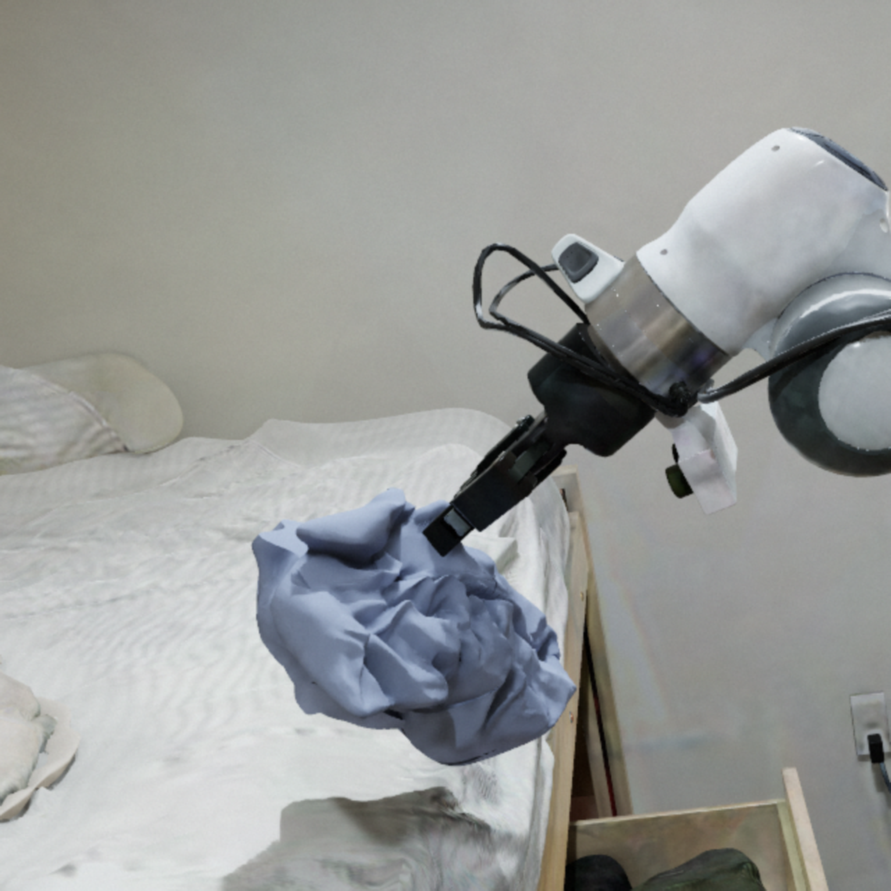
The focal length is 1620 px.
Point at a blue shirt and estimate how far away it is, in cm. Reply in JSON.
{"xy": [361, 657], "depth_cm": 96.4}
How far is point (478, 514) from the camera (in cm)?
100.5
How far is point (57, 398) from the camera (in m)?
2.715
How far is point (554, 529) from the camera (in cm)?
247.4
